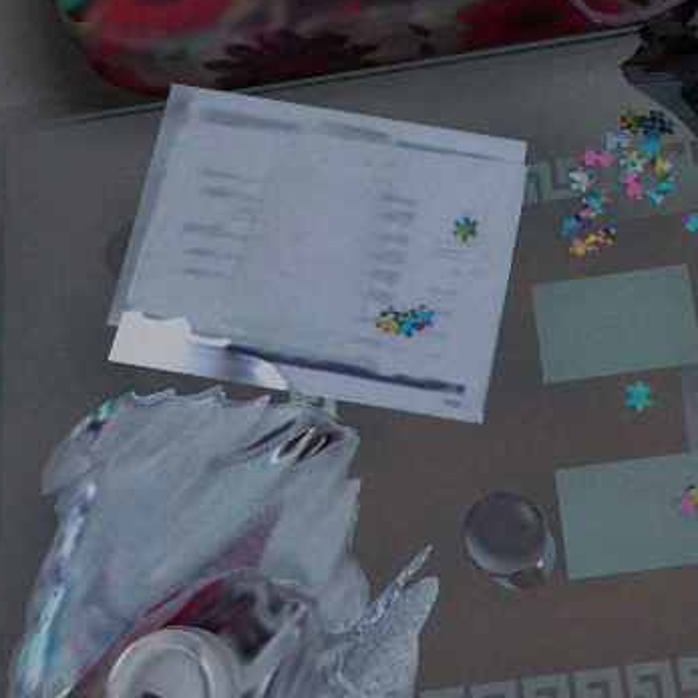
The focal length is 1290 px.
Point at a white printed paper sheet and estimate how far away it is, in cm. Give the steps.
Pixel: (355, 222)
Edge pixels: (134, 220), (506, 283)
Size in pixels = sqrt((506 - 134)**2 + (283 - 220)**2) = 377 px
True size ~ 31.3 cm
Depth = focal length * true size / size in pixels = 1290 * 31.3 / 377 = 107.1 cm
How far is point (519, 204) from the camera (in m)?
1.033
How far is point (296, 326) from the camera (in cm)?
101.3
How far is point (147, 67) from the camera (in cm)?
126.1
